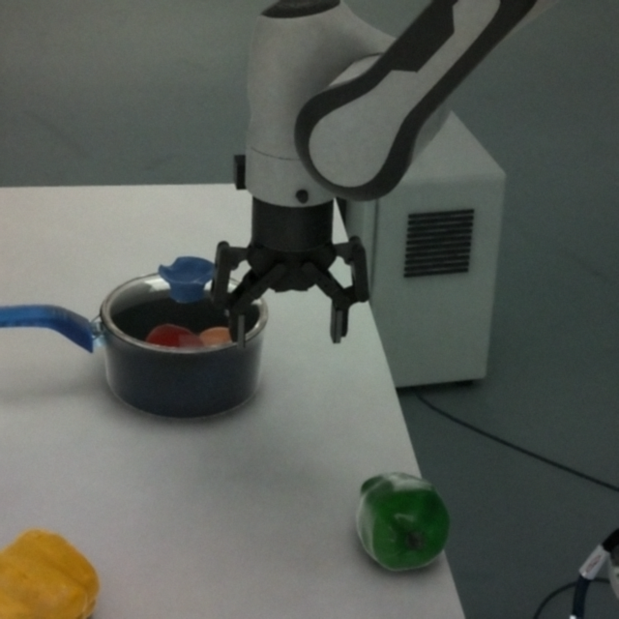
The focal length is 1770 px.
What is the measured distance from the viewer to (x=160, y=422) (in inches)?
70.86

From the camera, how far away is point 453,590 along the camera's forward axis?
5.178 feet

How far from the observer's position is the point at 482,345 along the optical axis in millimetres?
3267

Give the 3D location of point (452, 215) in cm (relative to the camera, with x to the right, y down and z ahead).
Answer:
(25.0, -16.6, 311.4)

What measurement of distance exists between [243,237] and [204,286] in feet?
1.192

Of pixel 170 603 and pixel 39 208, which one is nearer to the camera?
pixel 170 603

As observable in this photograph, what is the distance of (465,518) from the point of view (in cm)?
295.8

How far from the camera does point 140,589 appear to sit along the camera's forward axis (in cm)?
156.2

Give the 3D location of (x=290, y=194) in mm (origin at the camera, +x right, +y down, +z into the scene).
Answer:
(-17, -101, 1571)

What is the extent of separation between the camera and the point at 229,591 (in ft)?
5.132

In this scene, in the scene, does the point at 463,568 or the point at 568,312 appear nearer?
the point at 463,568

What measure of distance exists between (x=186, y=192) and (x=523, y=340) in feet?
4.471

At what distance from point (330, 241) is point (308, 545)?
0.281 metres

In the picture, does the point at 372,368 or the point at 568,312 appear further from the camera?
the point at 568,312

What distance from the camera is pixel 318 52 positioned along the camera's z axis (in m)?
1.514

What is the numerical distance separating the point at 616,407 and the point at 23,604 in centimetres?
197.4

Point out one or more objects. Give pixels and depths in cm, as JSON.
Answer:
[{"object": "green bell pepper", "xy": [397, 537], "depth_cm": 157.5}, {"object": "dark grey saucepan", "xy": [212, 395], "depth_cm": 179.3}]

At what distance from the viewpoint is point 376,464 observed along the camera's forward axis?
1.748 metres
